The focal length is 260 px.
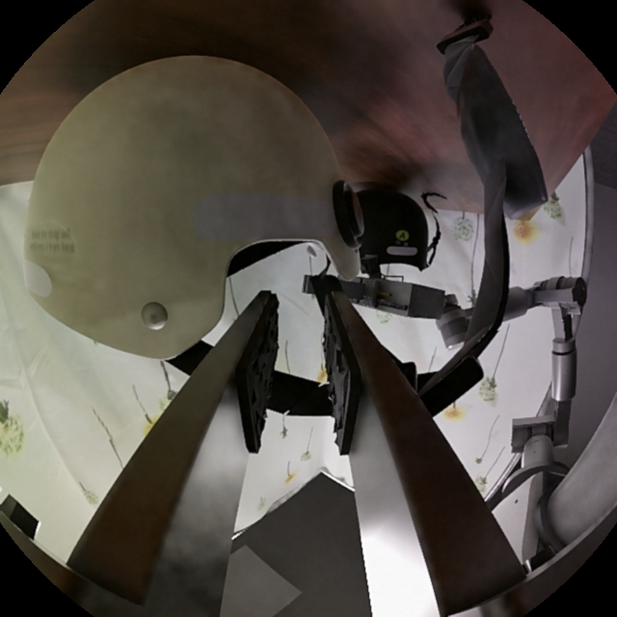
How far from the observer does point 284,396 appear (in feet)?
0.263

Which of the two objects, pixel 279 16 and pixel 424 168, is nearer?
pixel 279 16

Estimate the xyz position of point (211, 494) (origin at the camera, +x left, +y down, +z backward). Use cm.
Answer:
(1.2, 2.3, -2.5)

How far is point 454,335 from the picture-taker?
1.410 feet

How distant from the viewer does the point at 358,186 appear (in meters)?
0.517

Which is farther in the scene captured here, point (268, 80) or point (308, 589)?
point (308, 589)

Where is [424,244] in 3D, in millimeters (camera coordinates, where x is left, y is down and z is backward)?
(-232, -128, -471)

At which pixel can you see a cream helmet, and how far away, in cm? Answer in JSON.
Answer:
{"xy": [136, 221], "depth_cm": 6.6}

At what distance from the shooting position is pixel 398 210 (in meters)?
0.441

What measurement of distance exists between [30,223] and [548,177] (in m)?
0.458

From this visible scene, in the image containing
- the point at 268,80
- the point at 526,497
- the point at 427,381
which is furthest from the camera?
the point at 526,497

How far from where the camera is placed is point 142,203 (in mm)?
66

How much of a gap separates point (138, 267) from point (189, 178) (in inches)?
1.30

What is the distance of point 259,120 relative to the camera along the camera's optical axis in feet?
0.267

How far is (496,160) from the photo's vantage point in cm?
4.5

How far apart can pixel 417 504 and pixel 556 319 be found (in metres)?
0.688

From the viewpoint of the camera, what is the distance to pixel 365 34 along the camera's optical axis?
7.8 centimetres

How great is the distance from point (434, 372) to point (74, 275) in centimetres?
12.2
